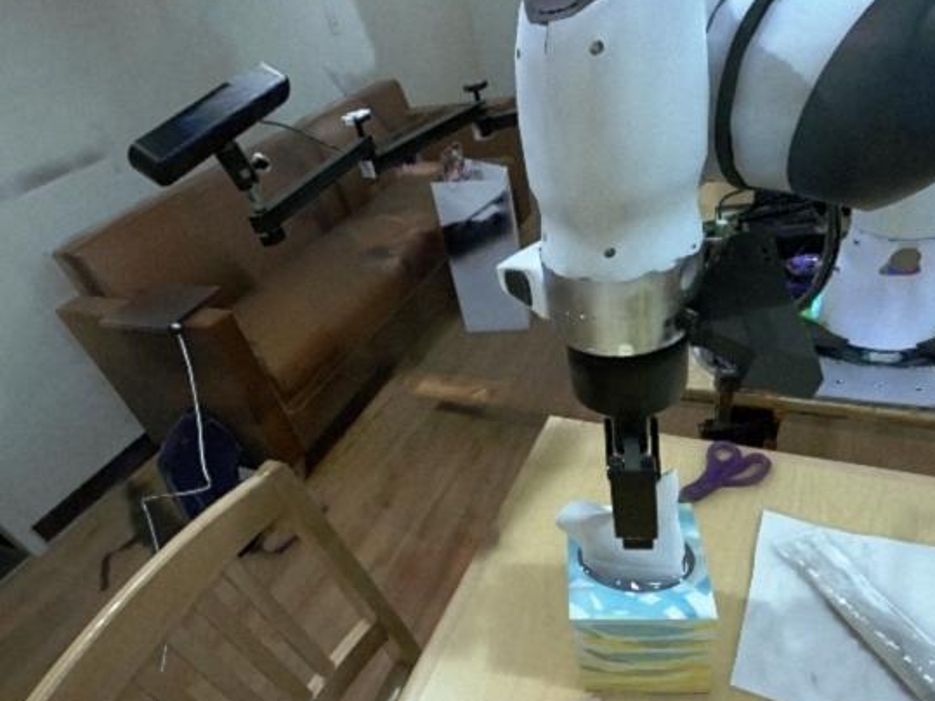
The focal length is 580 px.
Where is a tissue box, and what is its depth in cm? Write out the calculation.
Position in the image: (640, 625)
Opposite edges: (570, 623), (712, 594)
Size in pixels = sqrt((712 - 570)**2 + (623 - 594)**2) = 145 px
Real size ~ 11.2 cm
Depth = focal length * real size / size in pixels = 580 * 11.2 / 145 = 44.8 cm
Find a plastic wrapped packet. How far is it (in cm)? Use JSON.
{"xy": [880, 622], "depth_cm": 50.7}
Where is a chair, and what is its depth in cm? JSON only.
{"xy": [195, 559], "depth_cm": 65.4}
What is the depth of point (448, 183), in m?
2.097
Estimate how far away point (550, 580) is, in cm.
63.0
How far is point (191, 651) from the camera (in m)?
0.658
